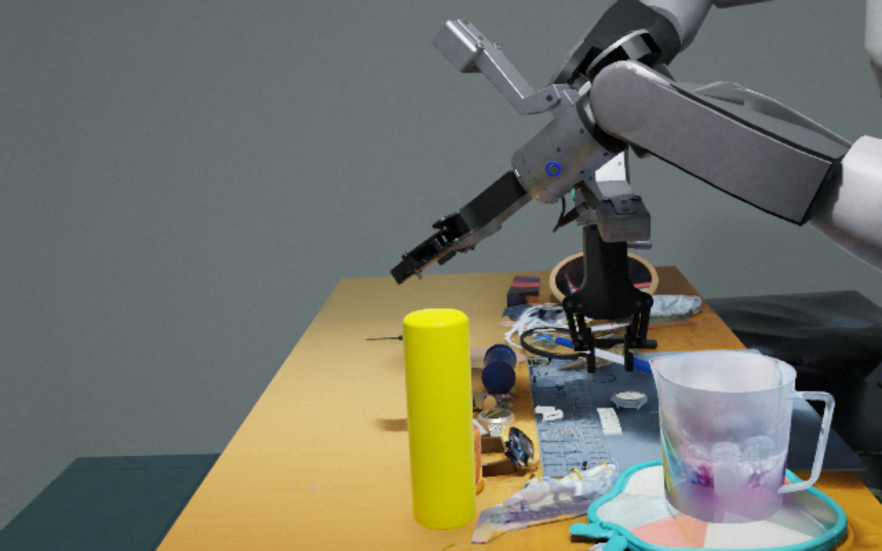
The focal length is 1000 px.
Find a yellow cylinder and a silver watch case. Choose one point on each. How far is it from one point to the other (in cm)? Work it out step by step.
Yellow cylinder: pixel (433, 495), depth: about 77.7 cm
Silver watch case: pixel (638, 401), depth: about 103.3 cm
Offset across the image: about 21.5 cm
Depth offset = 103.3 - 77.7 = 25.6 cm
Total distance = sqrt(offset across the image^2 + depth offset^2) = sqrt(21.5^2 + 25.6^2) = 33.4 cm
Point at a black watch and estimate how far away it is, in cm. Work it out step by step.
Pixel: (520, 451)
Edges: (501, 430), (512, 473)
Size in pixels = sqrt((512 - 501)^2 + (473 - 430)^2) = 44 px
Real size: about 4.1 cm
Depth = focal length * real size / size in pixels = 1000 * 4.1 / 44 = 93.2 cm
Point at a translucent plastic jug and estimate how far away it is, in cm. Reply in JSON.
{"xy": [725, 435], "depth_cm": 72.6}
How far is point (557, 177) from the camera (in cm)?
82.9
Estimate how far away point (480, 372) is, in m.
1.192
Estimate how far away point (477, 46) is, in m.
0.848
